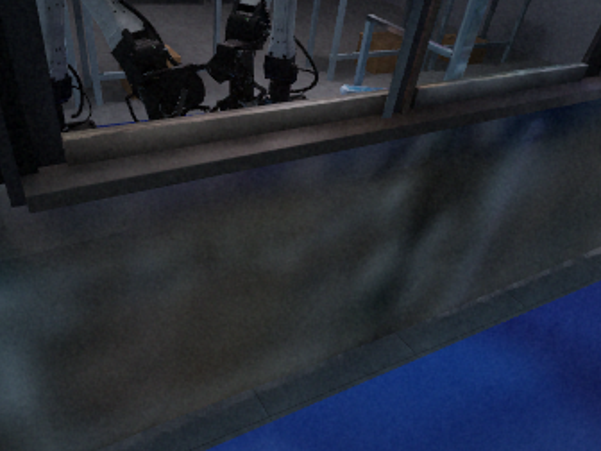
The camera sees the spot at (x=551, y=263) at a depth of two hundred twenty-three centimetres.
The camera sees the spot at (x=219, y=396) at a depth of one hundred forty-one centimetres.
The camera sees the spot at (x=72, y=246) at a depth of eighty-six centimetres.
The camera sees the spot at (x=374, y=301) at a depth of one hundred fifty-eight centimetres.
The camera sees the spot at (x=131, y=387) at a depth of one hundred eighteen centimetres.
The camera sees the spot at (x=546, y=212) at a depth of one hundred eighty-eight centimetres.
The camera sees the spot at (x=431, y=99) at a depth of one hundred eight centimetres.
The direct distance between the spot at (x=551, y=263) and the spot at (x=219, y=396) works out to one hundred sixty-three centimetres.
